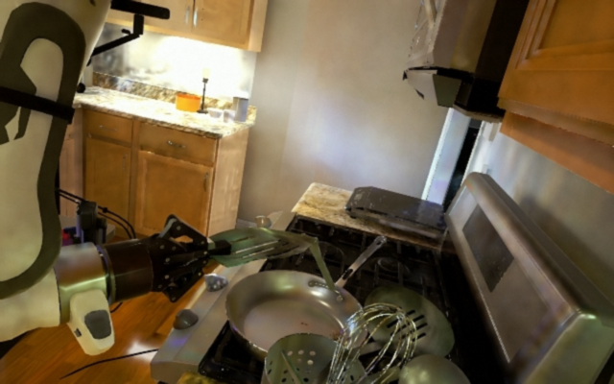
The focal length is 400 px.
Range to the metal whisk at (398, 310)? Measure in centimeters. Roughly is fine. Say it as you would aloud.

forty-six centimetres

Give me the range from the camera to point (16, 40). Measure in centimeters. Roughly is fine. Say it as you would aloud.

thirty-four centimetres

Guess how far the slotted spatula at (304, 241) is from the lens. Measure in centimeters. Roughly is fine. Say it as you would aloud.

sixty-eight centimetres

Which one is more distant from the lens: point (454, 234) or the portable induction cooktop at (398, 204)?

the portable induction cooktop at (398, 204)

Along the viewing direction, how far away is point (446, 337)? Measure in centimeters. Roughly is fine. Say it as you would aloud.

fifty-two centimetres

